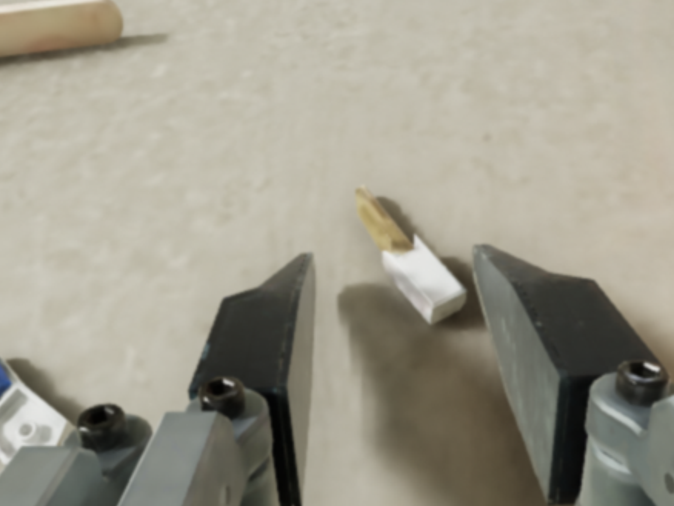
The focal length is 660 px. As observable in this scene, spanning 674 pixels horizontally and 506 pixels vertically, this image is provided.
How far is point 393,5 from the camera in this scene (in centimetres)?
20.2

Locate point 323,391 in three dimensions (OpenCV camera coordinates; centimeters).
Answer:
(-0.3, 2.8, 12.9)

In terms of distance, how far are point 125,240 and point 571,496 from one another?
11.3 centimetres

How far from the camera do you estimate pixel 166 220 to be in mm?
158

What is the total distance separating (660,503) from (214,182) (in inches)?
4.97

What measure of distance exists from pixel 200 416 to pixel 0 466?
0.282 feet

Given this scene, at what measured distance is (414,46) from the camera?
0.19 metres

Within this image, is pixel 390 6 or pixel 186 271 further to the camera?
pixel 390 6

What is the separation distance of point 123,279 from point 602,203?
0.11 m

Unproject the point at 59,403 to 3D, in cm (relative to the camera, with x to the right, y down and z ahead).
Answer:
(-5.7, 3.1, 13.1)

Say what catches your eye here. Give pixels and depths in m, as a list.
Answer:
- flat stick (100, 25): 0.196 m

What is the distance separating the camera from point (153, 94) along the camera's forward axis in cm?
18.6

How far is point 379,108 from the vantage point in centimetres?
17.6

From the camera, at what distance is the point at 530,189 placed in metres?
0.16

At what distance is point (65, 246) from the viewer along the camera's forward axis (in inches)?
6.13

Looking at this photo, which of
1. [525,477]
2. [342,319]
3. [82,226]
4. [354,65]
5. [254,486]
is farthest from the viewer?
[354,65]

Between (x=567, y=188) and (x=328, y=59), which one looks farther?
(x=328, y=59)

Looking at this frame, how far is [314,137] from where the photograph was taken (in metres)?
0.17
